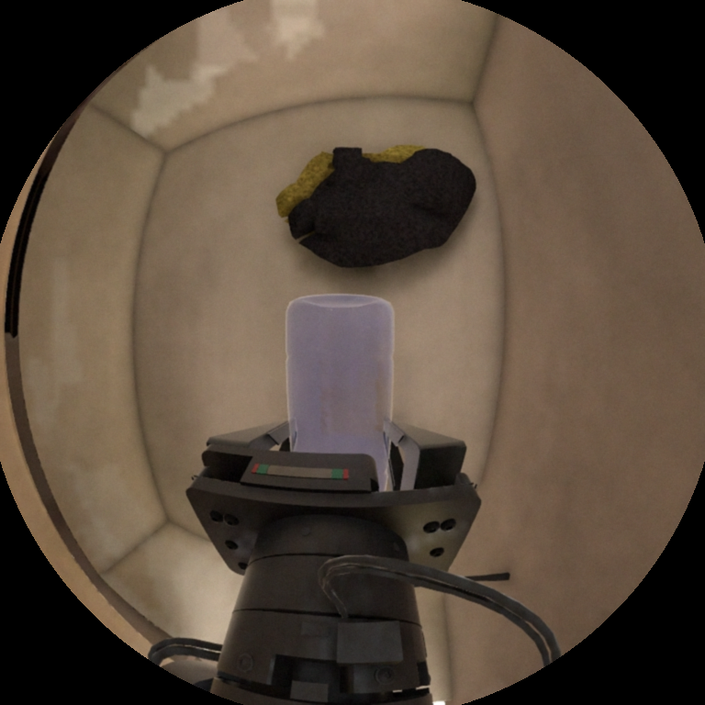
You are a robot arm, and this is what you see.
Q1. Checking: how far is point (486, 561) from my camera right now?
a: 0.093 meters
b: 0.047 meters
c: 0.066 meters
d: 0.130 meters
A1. d

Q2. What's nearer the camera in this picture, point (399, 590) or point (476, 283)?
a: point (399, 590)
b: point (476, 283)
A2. a

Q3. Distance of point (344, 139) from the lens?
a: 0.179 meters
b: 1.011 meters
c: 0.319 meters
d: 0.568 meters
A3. a

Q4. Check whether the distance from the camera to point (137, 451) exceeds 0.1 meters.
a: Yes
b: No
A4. a

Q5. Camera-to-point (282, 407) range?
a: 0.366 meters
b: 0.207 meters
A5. b

